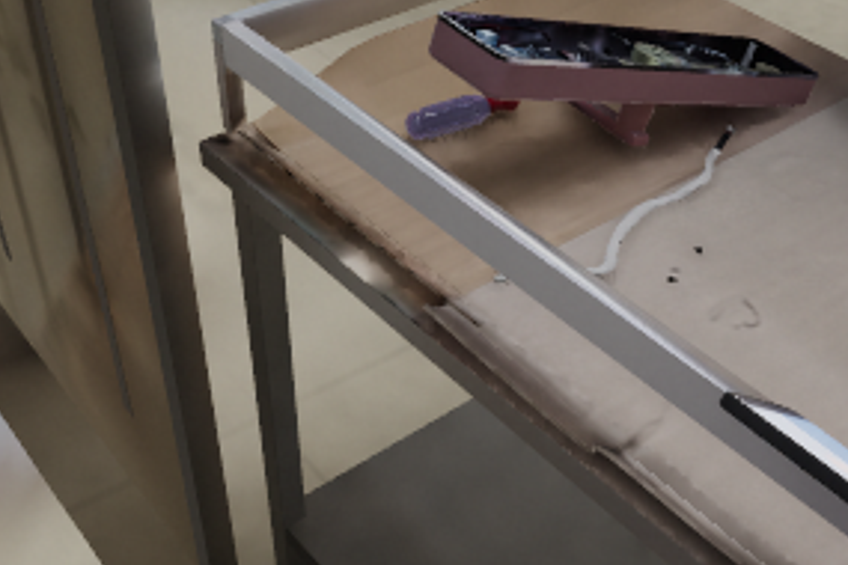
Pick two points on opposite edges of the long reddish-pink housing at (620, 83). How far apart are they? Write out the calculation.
Actual span ~ 8.6 cm
Edges: (616, 136), (626, 26)
Span in pixels = sqrt((626 - 616)**2 + (136 - 26)**2) = 110 px
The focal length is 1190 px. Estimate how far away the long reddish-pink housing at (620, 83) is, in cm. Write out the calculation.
Distance = focal length * actual span / span in pixels = 1190 * 8.6 / 110 = 93.0 cm
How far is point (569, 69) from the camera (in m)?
0.80
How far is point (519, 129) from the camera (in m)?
0.95
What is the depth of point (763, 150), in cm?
94.2
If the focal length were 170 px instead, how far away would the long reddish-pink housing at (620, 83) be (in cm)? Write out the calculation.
Distance = focal length * actual span / span in pixels = 170 * 8.6 / 110 = 13.3 cm
